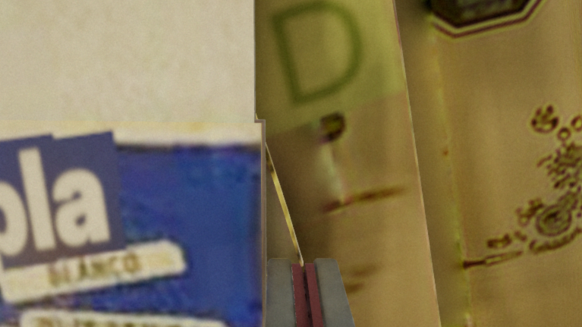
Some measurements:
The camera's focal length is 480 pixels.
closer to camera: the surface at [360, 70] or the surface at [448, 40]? the surface at [360, 70]
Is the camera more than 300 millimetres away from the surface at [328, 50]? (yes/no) no
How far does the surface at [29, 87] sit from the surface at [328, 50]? 94 millimetres
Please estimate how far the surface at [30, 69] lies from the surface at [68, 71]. 11 millimetres
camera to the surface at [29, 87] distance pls 134 millimetres
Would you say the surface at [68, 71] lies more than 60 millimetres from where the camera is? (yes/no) yes
